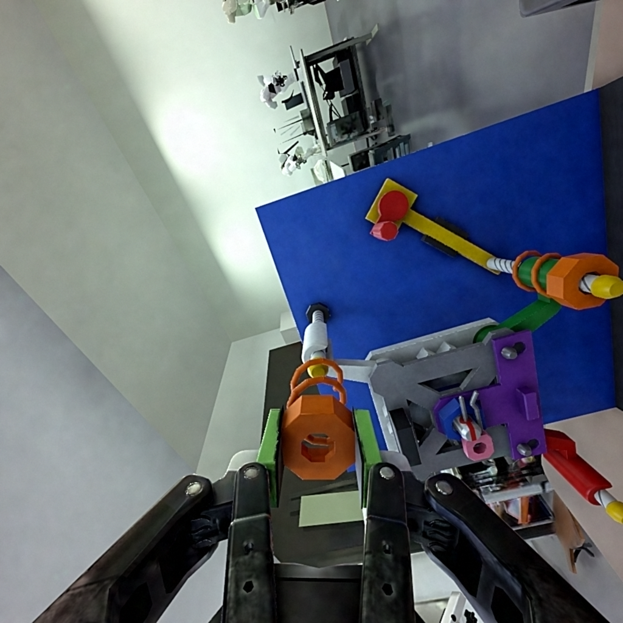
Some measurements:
The nut at (452, 434) is on the left or the right of the end effector? Answer: Right.
How far are the pincers' tips from the bolt at (472, 433) (cm)? Roughly is fine. Answer: 16 centimeters.
How far off are the gripper fingertips from the lock plate at (521, 404) (cm)? Roughly is fine. Answer: 21 centimeters.
